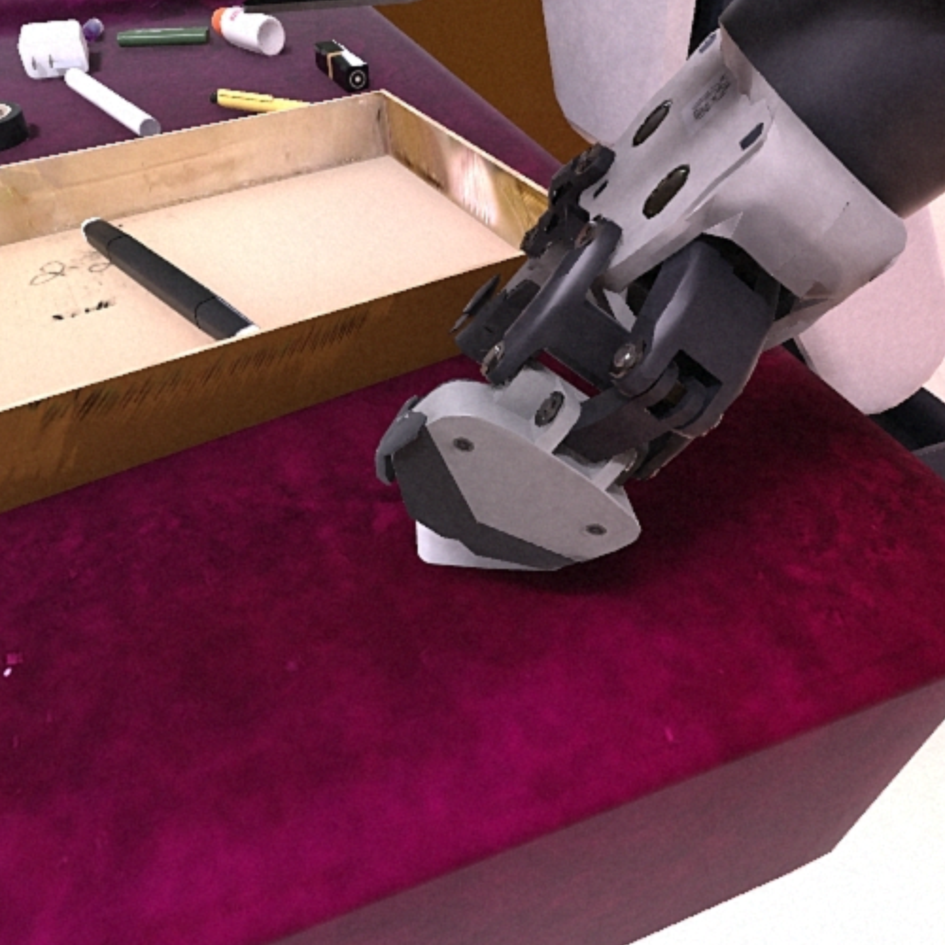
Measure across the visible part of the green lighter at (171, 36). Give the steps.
Real span ≈ 8.2 cm
Edges: (117, 38), (209, 35)
Apparent span = √((209 − 117)² + (38 − 35)²) = 92 px
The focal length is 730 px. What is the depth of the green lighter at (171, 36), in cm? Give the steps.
Distance from the camera = focal length × real span / apparent span = 730 × 8.2 / 92 = 65.1 cm
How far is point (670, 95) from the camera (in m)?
0.17
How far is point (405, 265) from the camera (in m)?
0.36
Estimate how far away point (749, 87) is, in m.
0.14
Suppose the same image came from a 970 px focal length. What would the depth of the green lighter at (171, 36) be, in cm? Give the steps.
Distance from the camera = focal length × real span / apparent span = 970 × 8.2 / 92 = 86.5 cm
